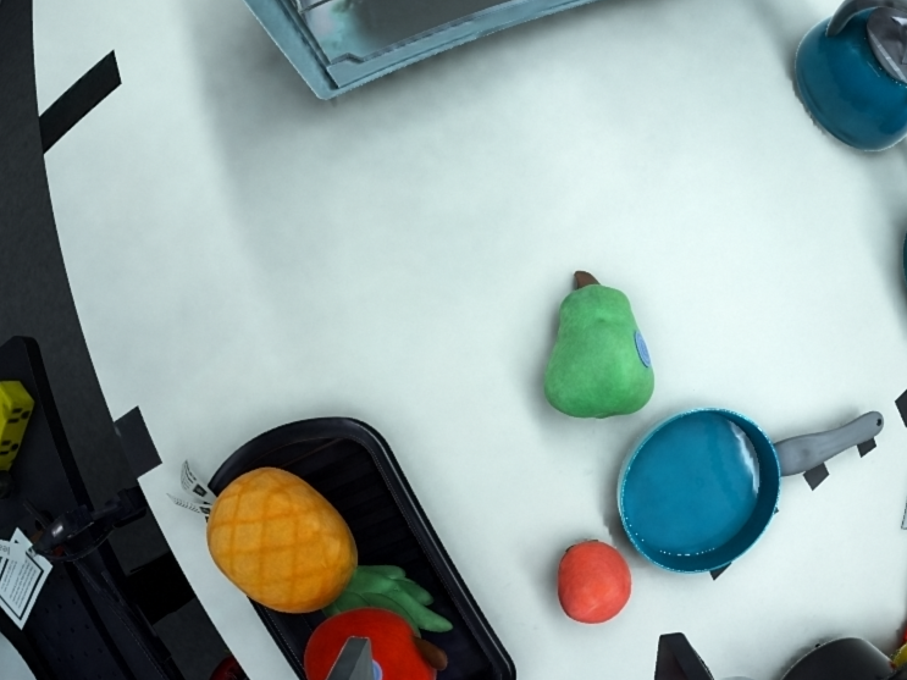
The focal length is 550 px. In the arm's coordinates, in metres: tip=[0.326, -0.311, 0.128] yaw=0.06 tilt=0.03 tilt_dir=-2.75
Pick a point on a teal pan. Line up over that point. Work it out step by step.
Teal pan: pixel (722, 479)
Where the gripper would land: (513, 490)
Offset right in the picture ≈ 0.146 m
Offset up in the picture ≈ 0.002 m
Picture right, in the arm's axes = (cos(yaw), sin(yaw)) = (cos(0.06), sin(0.06)) = (0.998, 0.060)
Picture up, in the arm's axes = (-sin(yaw), cos(yaw)) = (-0.060, 0.998)
Move = offset right * picture right + offset up * picture up = 0.146 * (0.998, 0.060) + 0.002 * (-0.060, 0.998) = (0.146, 0.011) m
Target = tip + move = (0.326, -0.311) + (0.146, 0.011) = (0.472, -0.300) m
Length of the move = sqrt(0.146^2 + 0.011^2) = 0.146 m
Already lined up (within 0.02 m)? 0.146 >= 0.02, so no
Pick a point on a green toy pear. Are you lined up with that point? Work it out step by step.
Green toy pear: pixel (610, 380)
Where the gripper would land: (513, 490)
Offset right in the picture ≈ 0.054 m
Offset up in the picture ≈ 0.079 m
Picture right, in the arm's axes = (cos(yaw), sin(yaw)) = (cos(0.06), sin(0.06)) = (0.998, 0.060)
Picture up, in the arm's axes = (-sin(yaw), cos(yaw)) = (-0.060, 0.998)
Move = offset right * picture right + offset up * picture up = 0.054 * (0.998, 0.060) + 0.079 * (-0.060, 0.998) = (0.049, 0.082) m
Target = tip + move = (0.326, -0.311) + (0.049, 0.082) = (0.375, -0.229) m
Length of the move = sqrt(0.049^2 + 0.082^2) = 0.096 m
Lined up (within 0.02 m)? 0.096 >= 0.02, so no
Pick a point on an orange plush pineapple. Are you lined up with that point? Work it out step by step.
Orange plush pineapple: pixel (256, 540)
Where the gripper would land: (513, 490)
Offset right in the picture ≈ -0.148 m
Offset up in the picture ≈ -0.016 m
Picture right, in the arm's axes = (cos(yaw), sin(yaw)) = (cos(0.06), sin(0.06)) = (0.998, 0.060)
Picture up, in the arm's axes = (-sin(yaw), cos(yaw)) = (-0.060, 0.998)
Move = offset right * picture right + offset up * picture up = -0.148 * (0.998, 0.060) + (-0.016) * (-0.060, 0.998) = (-0.147, -0.025) m
Target = tip + move = (0.326, -0.311) + (-0.147, -0.025) = (0.179, -0.336) m
Length of the move = sqrt((-0.147)^2 + (-0.025)^2) = 0.149 m
Lined up (within 0.02 m)? 0.149 >= 0.02, so no
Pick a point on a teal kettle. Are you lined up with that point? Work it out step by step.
Teal kettle: pixel (850, 78)
Where the gripper would land: (513, 490)
Offset right in the picture ≈ 0.252 m
Offset up in the picture ≈ 0.287 m
Picture right, in the arm's axes = (cos(yaw), sin(yaw)) = (cos(0.06), sin(0.06)) = (0.998, 0.060)
Picture up, in the arm's axes = (-sin(yaw), cos(yaw)) = (-0.060, 0.998)
Move = offset right * picture right + offset up * picture up = 0.252 * (0.998, 0.060) + 0.287 * (-0.060, 0.998) = (0.234, 0.302) m
Target = tip + move = (0.326, -0.311) + (0.234, 0.302) = (0.560, -0.009) m
Length of the move = sqrt(0.234^2 + 0.302^2) = 0.382 m
Lined up (within 0.02 m)? 0.382 >= 0.02, so no
